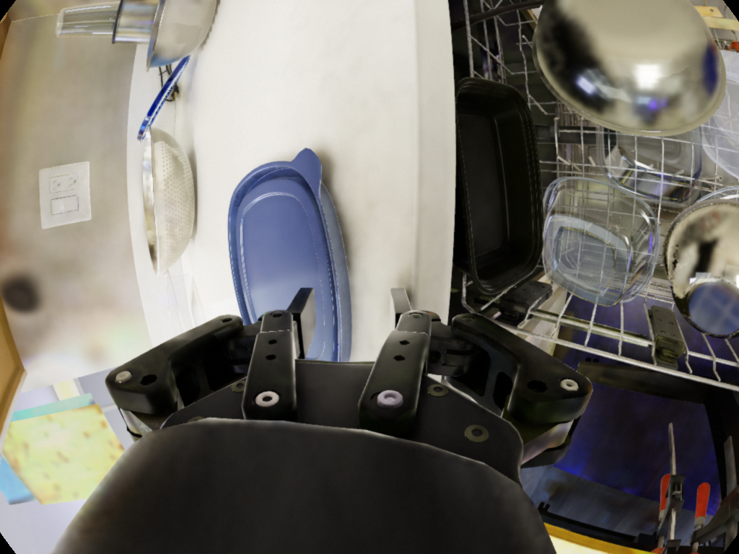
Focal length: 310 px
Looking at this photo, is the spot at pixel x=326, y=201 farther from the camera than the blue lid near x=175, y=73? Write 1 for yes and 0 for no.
0
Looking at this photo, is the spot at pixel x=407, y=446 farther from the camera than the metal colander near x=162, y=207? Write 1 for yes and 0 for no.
0
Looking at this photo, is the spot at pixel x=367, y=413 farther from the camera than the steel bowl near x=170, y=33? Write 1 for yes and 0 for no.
0
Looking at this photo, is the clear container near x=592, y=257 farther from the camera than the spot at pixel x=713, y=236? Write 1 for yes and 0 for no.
1
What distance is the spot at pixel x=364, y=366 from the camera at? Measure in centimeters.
about 8.3 cm
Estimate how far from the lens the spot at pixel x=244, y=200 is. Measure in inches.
about 10.4 in
